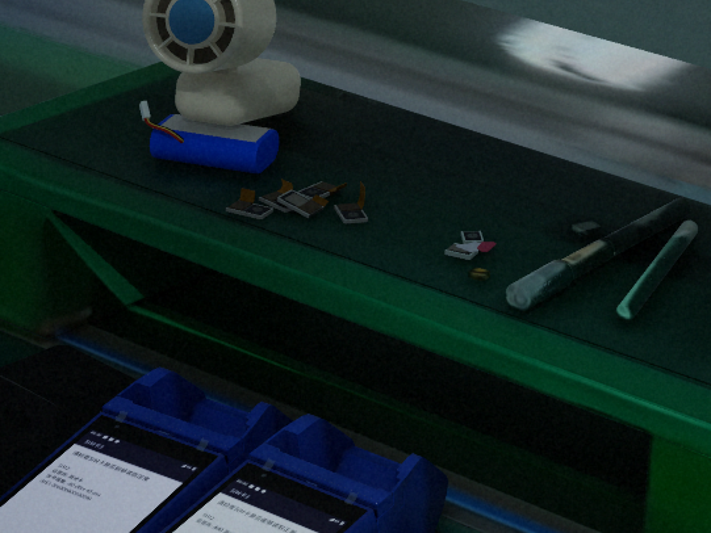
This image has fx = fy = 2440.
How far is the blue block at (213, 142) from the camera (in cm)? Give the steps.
Physical size ≈ 7.3 cm
Opposite edges: (152, 129), (275, 156)
Apparent size = √((275 − 152)² + (156 − 129)²) = 126 px
Depth = focal length × physical size / apparent size = 2440 × 7.3 / 126 = 141.4 cm
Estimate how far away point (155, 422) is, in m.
1.236
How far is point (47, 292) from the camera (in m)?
1.430
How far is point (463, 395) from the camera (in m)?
1.408
